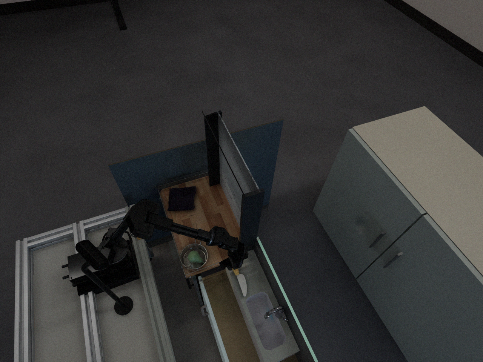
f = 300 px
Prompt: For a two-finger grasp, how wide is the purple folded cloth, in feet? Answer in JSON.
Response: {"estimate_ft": 0.3}

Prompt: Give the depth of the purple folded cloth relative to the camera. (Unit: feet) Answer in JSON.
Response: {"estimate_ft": 4.0}

